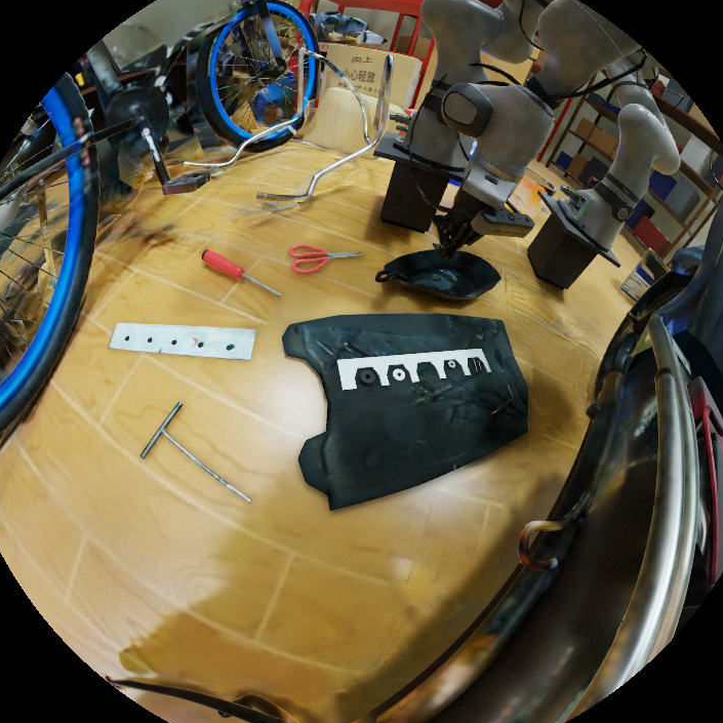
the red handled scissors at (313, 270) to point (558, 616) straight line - 23.0in
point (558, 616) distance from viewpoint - 3.5in
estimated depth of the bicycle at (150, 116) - 12.8in
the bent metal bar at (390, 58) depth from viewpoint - 17.4in
